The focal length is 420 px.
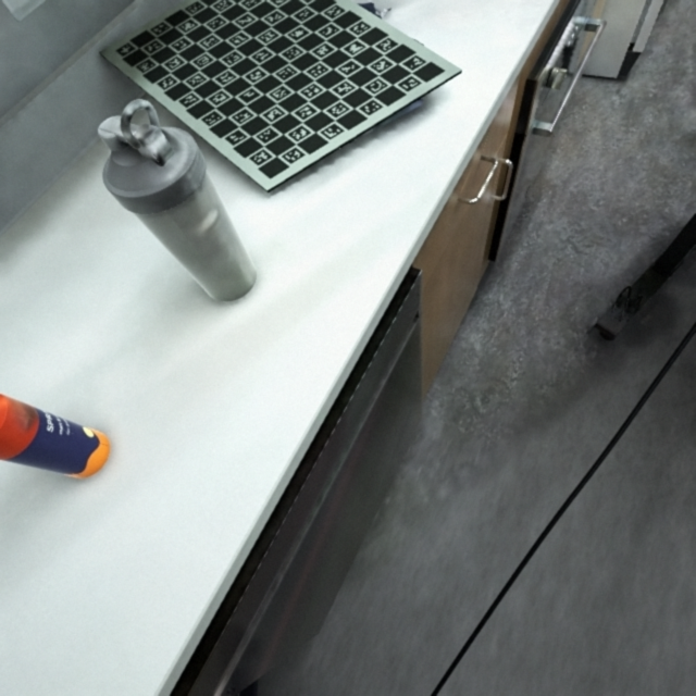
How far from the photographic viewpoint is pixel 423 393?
1190 millimetres

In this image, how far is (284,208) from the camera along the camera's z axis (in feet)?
1.957

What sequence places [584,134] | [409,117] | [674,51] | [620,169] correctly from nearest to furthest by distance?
1. [409,117]
2. [620,169]
3. [584,134]
4. [674,51]

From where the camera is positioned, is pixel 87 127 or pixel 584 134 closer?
pixel 87 127

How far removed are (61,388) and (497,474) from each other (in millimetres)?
1095

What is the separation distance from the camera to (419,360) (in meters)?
0.829

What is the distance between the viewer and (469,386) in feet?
4.416

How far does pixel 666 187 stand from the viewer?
1.560m

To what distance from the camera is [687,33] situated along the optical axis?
1.904 meters

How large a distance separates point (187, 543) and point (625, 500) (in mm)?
1179

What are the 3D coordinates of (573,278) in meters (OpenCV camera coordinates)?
(0.775, -0.237, 1.455)

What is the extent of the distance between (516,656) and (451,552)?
0.261 meters

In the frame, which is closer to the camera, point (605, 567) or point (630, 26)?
point (605, 567)

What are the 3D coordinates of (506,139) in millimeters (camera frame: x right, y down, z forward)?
(333, -438, 891)

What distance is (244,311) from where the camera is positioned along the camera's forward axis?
529 mm

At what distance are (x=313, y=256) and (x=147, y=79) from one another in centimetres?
42.5

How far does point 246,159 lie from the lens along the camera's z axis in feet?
2.012

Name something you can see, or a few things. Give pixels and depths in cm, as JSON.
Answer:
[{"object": "cylindrical canister", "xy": [57, 439], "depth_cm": 40.4}, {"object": "flat rectangular board", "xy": [268, 91], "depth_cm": 63.6}, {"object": "oven door", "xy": [526, 171], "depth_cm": 118.1}, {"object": "shaker bottle", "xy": [168, 191], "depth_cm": 37.0}]
